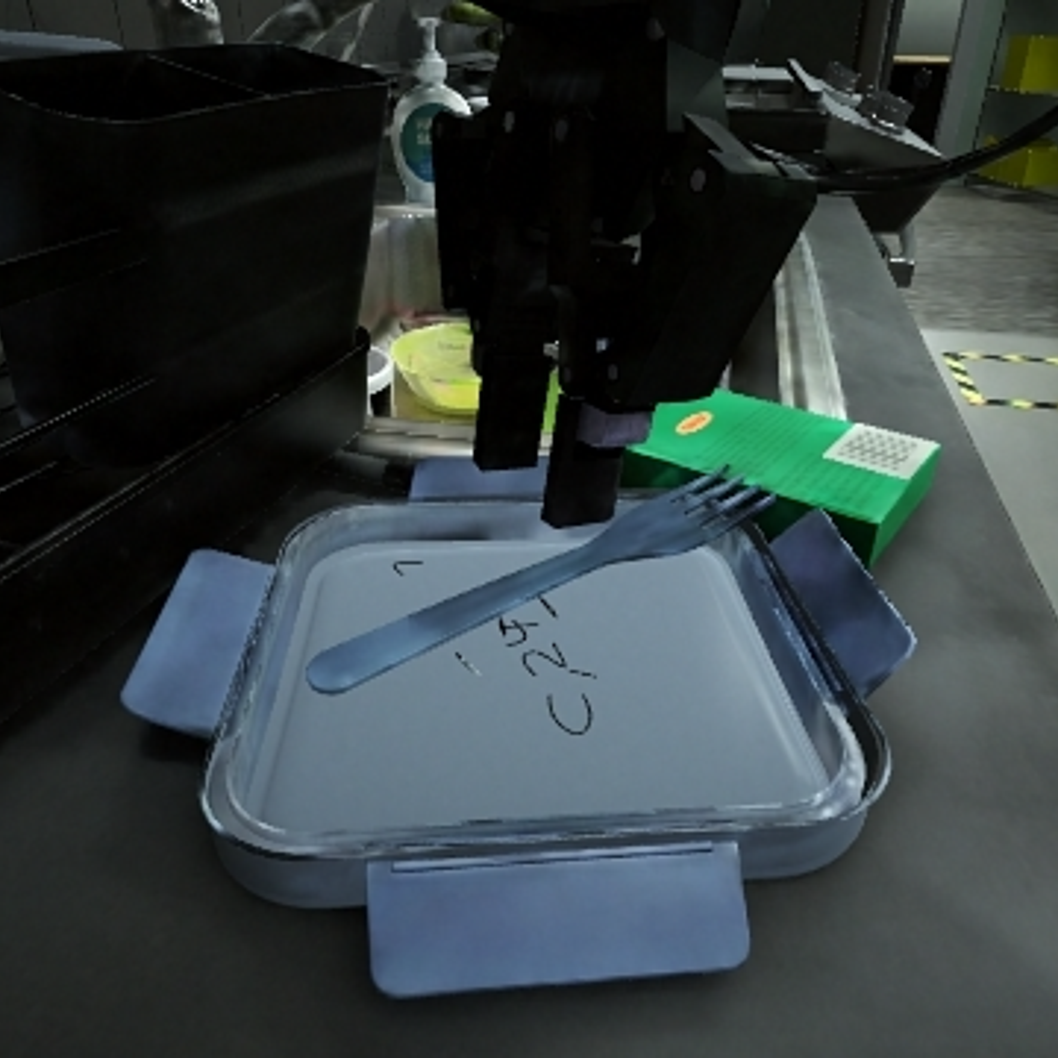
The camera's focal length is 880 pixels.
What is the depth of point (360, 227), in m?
0.346
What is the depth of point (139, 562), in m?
0.274
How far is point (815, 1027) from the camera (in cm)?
17.9
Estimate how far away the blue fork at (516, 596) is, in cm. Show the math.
True size ~ 17.1 cm
Endpoints: (313, 690), (759, 485)
Size in the image = sqrt((759 - 313)**2 + (690 - 485)**2) = 491 px
Distance from the camera = focal length * true size / size in the image = 880 * 17.1 / 491 = 30.6 cm
